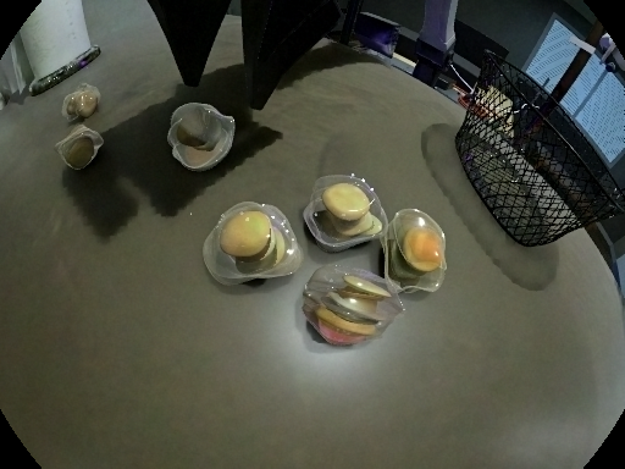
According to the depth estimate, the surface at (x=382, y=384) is 10.4 cm from the camera.
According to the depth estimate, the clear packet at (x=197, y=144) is 13.6 cm from the camera.
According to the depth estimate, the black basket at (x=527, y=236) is 17.4 cm from the camera.
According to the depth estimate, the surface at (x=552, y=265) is 16.8 cm from the camera.
